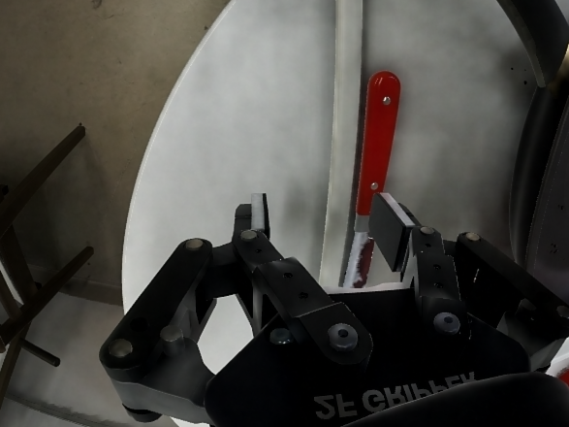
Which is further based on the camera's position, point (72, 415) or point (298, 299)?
point (72, 415)

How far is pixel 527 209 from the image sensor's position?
17.9 centimetres

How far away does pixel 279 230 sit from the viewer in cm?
22.6

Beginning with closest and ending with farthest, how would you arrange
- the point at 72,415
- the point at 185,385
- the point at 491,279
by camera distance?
the point at 185,385 → the point at 491,279 → the point at 72,415

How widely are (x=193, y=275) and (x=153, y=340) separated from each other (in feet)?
0.093

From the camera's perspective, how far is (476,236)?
0.120 metres

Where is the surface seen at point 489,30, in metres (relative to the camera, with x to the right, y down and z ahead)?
(0.132, -0.110, 0.169)

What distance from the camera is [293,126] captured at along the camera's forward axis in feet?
0.637

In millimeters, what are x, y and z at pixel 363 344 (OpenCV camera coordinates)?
(17, 28, 69)

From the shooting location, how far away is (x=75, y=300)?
103.9 centimetres

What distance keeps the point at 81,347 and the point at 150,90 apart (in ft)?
2.628

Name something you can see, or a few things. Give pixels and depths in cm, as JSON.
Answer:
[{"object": "red handled knife", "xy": [358, 266], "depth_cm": 23.3}]

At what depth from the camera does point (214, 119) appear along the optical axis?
0.188 metres

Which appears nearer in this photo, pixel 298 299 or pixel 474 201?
pixel 298 299

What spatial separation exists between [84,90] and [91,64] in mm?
81

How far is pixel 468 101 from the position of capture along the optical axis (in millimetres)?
190

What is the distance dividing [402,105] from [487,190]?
0.096 m

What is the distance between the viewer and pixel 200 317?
0.111 m
